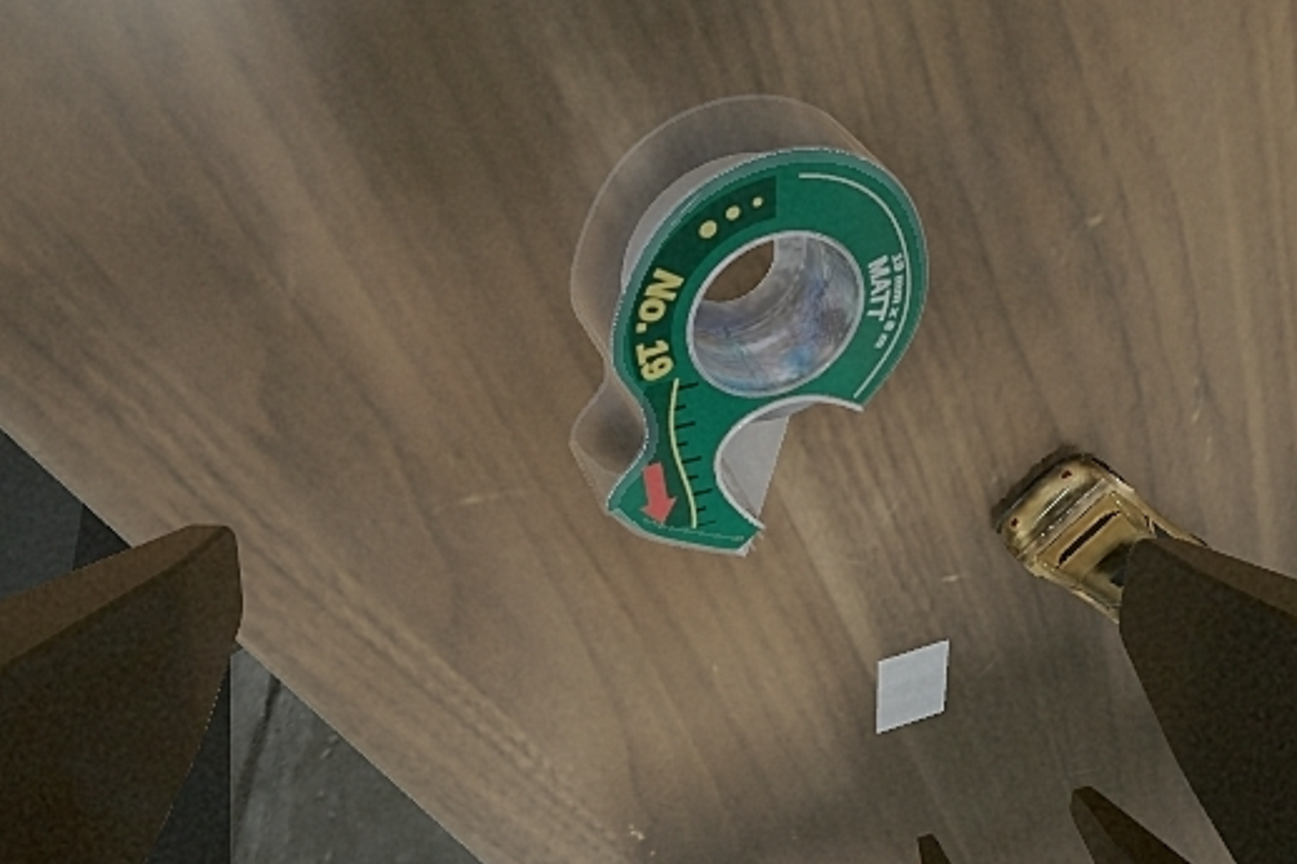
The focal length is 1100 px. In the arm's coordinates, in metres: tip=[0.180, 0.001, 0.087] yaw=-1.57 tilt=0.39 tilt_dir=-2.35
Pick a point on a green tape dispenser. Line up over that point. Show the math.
Green tape dispenser: pixel (677, 376)
Spot straight below the gripper: (496, 205)
Gap right in the image ≈ 0.025 m
Gap up in the image ≈ -0.023 m
Image right, in the arm's axes = (cos(yaw), sin(yaw)) = (cos(-1.57), sin(-1.57)) = (0.001, -1.000)
Image up, in the arm's axes = (-sin(yaw), cos(yaw)) = (1.000, 0.001)
Move = gap right · image right + gap up · image up = 0.025 · (0.001, -1.000) + (-0.023) · (1.000, 0.001) = (-0.023, -0.025) m
Goal = tip + move = (0.180, 0.001) + (-0.023, -0.025) = (0.157, -0.024) m
Length of the move = √((-0.023)² + (-0.025)²) = 0.034 m
Lined up before moving (within 0.02 m)? 0.034 ≥ 0.02, so no
